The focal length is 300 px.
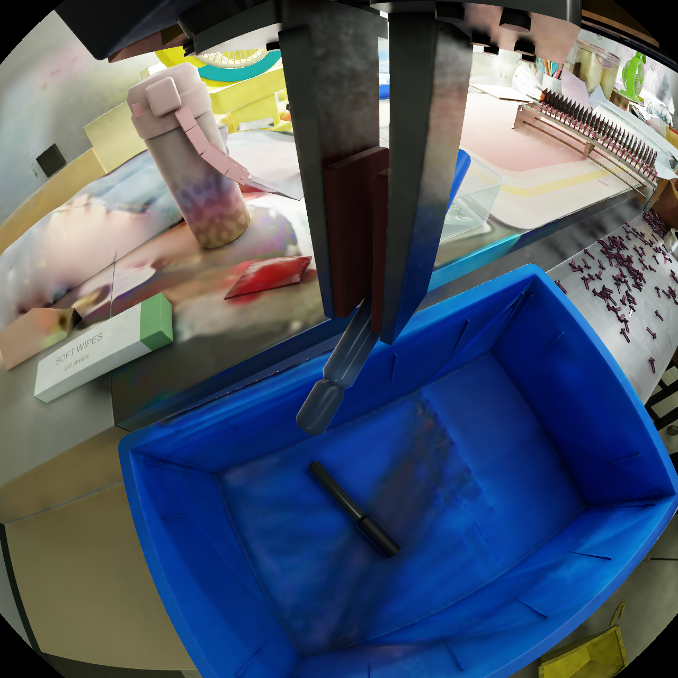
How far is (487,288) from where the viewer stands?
243 millimetres

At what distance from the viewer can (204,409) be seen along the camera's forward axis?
0.212 metres

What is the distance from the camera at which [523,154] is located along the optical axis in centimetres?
37.7

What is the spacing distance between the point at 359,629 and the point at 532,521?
0.233m

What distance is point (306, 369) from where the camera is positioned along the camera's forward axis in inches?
8.72

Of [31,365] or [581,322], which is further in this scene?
[31,365]

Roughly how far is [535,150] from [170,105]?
1.856ft

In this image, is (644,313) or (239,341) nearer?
(239,341)

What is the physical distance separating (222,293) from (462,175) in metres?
0.240

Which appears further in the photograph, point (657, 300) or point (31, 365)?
point (657, 300)

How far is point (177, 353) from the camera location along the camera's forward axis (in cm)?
24.6

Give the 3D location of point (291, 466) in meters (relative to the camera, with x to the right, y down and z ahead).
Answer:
(-0.055, 0.148, 0.324)

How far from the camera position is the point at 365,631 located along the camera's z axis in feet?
0.717

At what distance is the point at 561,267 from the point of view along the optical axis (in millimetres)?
436

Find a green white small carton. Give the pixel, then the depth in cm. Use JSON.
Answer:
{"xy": [73, 362], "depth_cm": 22.8}

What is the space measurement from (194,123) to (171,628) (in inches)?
22.32

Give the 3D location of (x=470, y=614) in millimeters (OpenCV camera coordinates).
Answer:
(128, 270, 185)

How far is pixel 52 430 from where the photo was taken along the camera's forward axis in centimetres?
21.4

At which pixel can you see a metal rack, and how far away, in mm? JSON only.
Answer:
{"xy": [525, 118], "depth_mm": 434}
